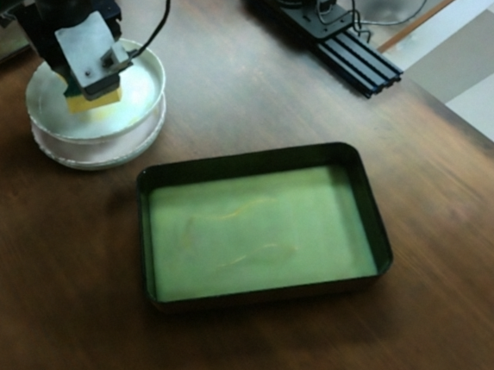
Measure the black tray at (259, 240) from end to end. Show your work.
Actual size ~ 27.2 cm
Edge pixels: (139, 242), (379, 210)
Size in pixels = sqrt((379 - 139)**2 + (242 - 210)**2) = 242 px
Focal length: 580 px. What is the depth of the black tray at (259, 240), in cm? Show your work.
Distance from the camera = focal length * actual size / size in pixels = 580 * 27.2 / 242 = 65.2 cm
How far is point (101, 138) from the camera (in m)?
0.710
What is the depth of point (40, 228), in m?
0.727
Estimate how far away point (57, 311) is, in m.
0.662
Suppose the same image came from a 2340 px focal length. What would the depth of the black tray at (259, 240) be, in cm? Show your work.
Distance from the camera = focal length * actual size / size in pixels = 2340 * 27.2 / 242 = 263.0 cm
